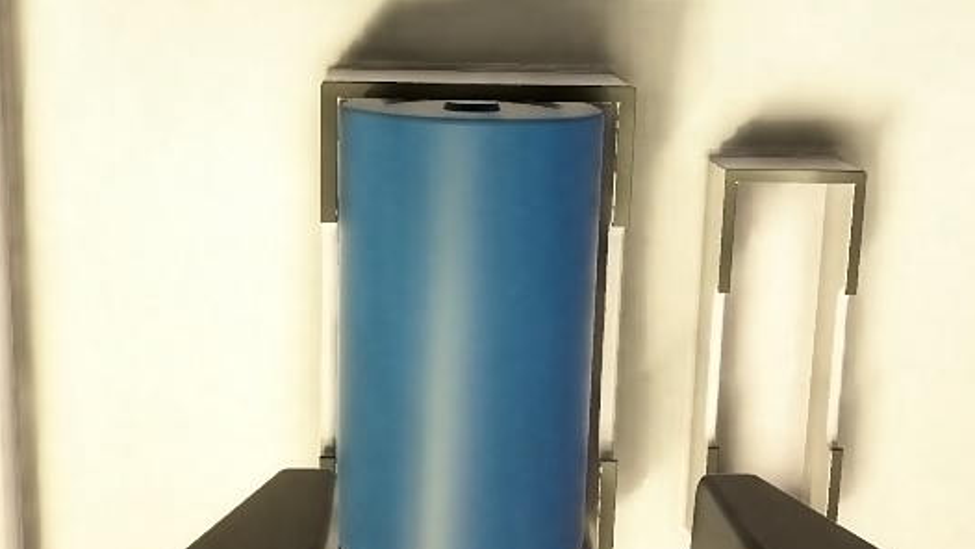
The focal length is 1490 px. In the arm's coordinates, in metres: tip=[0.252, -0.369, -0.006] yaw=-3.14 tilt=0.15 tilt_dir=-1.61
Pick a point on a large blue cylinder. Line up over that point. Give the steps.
Large blue cylinder: pixel (429, 407)
Where the gripper would land: (468, 324)
Offset right in the image ~ -0.004 m
Offset up in the image ~ -0.011 m
Image right, in the arm's axes = (cos(yaw), sin(yaw)) = (cos(-3.14), sin(-3.14)) = (-1.000, -0.002)
Image up, in the arm's axes = (-sin(yaw), cos(yaw)) = (0.002, -1.000)
Move = offset right * image right + offset up * image up = -0.004 * (-1.000, -0.002) + (-0.011) * (0.002, -1.000) = (0.004, 0.011) m
Goal = tip + move = (0.252, -0.369) + (0.004, 0.011) = (0.256, -0.358) m
Length of the move = sqrt(0.004**2 + 0.011**2) = 0.012 m
Lined up already (within 0.02 m)? 0.012 < 0.02, so yes
